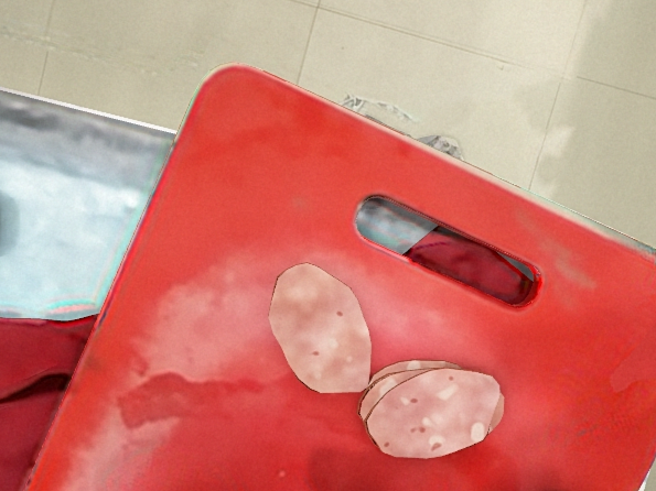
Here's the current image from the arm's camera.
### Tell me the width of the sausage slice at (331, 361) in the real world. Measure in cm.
4 centimetres

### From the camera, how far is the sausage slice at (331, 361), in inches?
8 inches

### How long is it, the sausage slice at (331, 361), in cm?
6 centimetres

